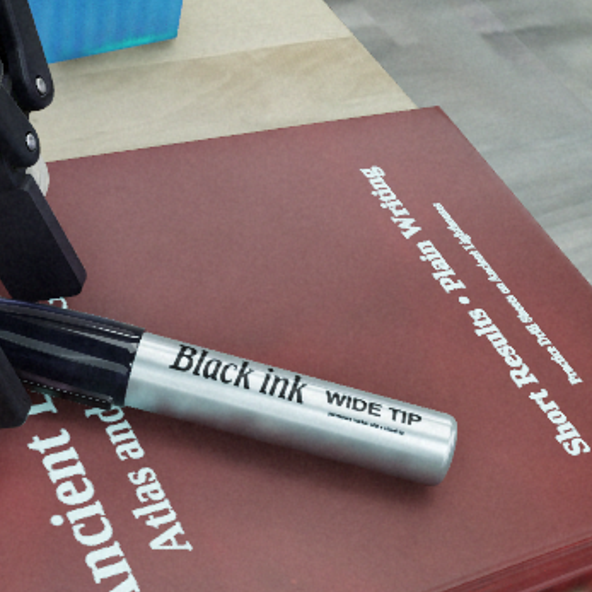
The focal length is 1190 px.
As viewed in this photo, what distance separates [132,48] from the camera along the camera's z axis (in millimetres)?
511

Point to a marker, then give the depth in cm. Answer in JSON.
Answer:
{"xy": [200, 391], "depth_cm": 31.3}

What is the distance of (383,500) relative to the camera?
322 mm

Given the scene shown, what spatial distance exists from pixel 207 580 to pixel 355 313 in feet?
0.366

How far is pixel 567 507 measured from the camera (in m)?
0.335

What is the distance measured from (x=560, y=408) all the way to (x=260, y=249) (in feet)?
0.351

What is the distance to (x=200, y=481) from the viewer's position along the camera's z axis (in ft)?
1.028

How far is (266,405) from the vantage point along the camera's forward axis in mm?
314

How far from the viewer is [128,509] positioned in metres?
0.302

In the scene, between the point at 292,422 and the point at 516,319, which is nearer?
the point at 292,422

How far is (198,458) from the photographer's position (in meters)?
0.319

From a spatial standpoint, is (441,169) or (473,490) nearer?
(473,490)

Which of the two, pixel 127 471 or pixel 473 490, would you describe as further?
pixel 473 490

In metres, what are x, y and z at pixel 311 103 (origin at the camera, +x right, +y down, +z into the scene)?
(0.007, -0.082, 0.513)

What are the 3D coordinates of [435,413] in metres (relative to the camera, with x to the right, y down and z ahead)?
(0.038, 0.032, 0.323)

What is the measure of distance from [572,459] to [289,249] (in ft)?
0.367

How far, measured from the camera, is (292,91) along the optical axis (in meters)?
0.516
